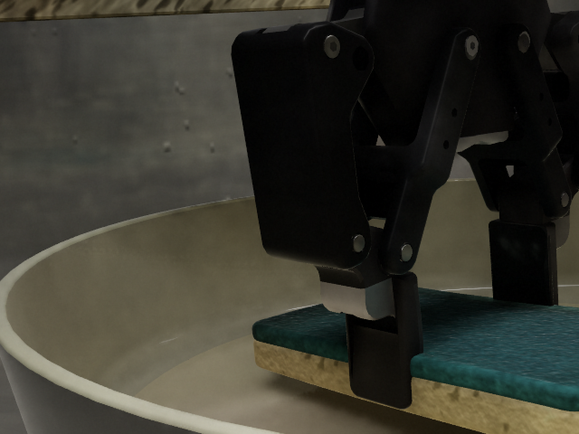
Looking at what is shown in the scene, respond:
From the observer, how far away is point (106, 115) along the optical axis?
15.32 inches

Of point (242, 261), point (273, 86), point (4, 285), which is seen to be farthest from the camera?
point (242, 261)

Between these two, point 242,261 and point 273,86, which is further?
point 242,261

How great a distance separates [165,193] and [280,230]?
19.8 cm

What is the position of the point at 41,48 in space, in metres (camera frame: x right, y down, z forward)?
(-0.105, -0.071, 0.371)

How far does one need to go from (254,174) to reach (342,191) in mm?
25

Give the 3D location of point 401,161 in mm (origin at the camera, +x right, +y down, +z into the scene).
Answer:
(29, -14, 228)

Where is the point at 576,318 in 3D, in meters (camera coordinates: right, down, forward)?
(0.086, 0.030, 0.261)

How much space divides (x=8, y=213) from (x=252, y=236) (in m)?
0.10

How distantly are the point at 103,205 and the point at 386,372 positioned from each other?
195mm

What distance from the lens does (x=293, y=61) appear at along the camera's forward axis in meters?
0.20

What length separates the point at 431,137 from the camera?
0.22 metres

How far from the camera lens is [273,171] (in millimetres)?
214

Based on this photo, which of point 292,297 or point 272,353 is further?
point 292,297

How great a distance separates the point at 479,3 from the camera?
0.24m

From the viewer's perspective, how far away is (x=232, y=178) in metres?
0.43

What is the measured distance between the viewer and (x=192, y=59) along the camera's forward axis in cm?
40.9

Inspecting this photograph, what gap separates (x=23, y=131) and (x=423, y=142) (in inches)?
8.18

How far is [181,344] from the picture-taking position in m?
0.32

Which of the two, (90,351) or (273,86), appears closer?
(273,86)

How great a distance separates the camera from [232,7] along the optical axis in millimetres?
419

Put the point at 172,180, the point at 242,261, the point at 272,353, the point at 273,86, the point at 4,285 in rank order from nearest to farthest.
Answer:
the point at 273,86, the point at 4,285, the point at 272,353, the point at 242,261, the point at 172,180

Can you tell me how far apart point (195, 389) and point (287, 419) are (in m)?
0.04
